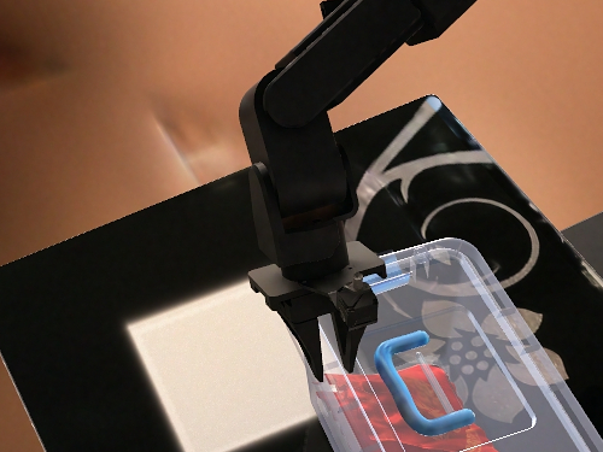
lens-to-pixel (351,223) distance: 1.36 m
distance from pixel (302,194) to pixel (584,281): 0.47 m
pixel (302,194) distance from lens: 0.95 m
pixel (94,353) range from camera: 1.25 m
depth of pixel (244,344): 1.25 m
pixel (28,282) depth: 1.31 m
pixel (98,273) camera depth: 1.32 m
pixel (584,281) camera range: 1.30 m
